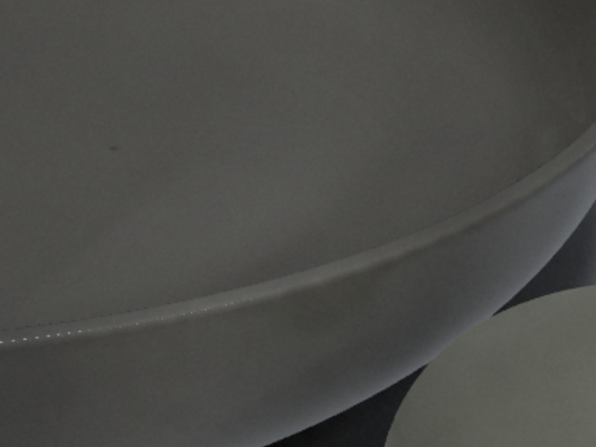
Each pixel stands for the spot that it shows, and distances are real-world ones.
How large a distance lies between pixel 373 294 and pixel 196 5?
13.0 centimetres

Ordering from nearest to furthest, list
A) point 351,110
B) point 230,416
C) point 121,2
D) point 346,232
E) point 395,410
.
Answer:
point 230,416
point 395,410
point 346,232
point 351,110
point 121,2

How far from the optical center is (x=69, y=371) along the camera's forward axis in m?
0.141

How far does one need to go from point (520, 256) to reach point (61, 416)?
5.4 cm

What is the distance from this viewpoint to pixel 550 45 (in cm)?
24.9

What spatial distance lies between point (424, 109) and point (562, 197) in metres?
0.072

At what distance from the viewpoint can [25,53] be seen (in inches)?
9.99

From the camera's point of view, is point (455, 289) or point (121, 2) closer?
point (455, 289)

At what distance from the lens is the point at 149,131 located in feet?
0.765

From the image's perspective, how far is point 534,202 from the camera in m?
0.166

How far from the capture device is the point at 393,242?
0.503 feet

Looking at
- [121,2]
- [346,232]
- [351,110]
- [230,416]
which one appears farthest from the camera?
[121,2]

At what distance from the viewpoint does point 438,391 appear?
0.133 metres

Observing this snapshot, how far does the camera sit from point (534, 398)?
0.121 metres

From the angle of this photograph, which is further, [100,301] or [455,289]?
[100,301]

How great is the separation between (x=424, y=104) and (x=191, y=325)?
10.9cm

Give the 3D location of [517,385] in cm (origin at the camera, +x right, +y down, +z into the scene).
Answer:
(1.7, 1.2, 12.4)

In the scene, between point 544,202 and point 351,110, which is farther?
point 351,110

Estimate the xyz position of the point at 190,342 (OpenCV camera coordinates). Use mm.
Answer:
(-9, 10, 144)

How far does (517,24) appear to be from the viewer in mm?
259

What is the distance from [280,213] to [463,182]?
26mm

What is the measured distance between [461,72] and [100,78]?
0.055 meters

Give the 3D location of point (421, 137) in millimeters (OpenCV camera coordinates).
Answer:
(18, -12, 235)
